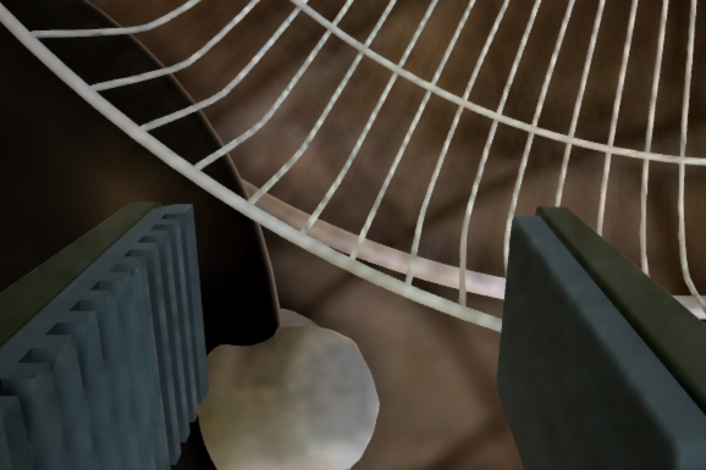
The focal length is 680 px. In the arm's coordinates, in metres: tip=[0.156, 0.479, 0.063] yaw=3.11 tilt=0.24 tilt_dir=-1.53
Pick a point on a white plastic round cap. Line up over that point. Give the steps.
White plastic round cap: pixel (297, 436)
Where the gripper would land: (359, 263)
Error right in the picture ≈ -0.014 m
Error up in the picture ≈ -0.038 m
Picture right, in the arm's axes = (cos(yaw), sin(yaw)) = (cos(3.11), sin(3.11)) = (-1.000, 0.032)
Picture up, in the arm's axes = (-sin(yaw), cos(yaw)) = (-0.032, -1.000)
Move = error right * picture right + error up * picture up = -0.014 * (-1.000, 0.032) + (-0.038) * (-0.032, -1.000) = (0.015, 0.038) m
Target = tip + move = (0.156, 0.479) + (0.015, 0.038) = (0.171, 0.517) m
Length of the move = sqrt(0.015^2 + 0.038^2) = 0.041 m
Lined up to begin with (within 0.02 m)? 0.041 >= 0.02, so no
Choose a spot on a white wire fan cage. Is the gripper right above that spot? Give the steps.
White wire fan cage: pixel (71, 78)
Where the gripper would land: (359, 263)
Error right in the picture ≈ -0.052 m
Error up in the picture ≈ 0.033 m
Picture right, in the arm's axes = (cos(yaw), sin(yaw)) = (cos(3.11), sin(3.11)) = (-1.000, 0.032)
Picture up, in the arm's axes = (-sin(yaw), cos(yaw)) = (-0.032, -1.000)
Move = error right * picture right + error up * picture up = -0.052 * (-1.000, 0.032) + 0.033 * (-0.032, -1.000) = (0.051, -0.035) m
Target = tip + move = (0.156, 0.479) + (0.051, -0.035) = (0.207, 0.444) m
Length of the move = sqrt(0.051^2 + (-0.035)^2) = 0.062 m
Lined up (within 0.02 m)? 0.062 >= 0.02, so no
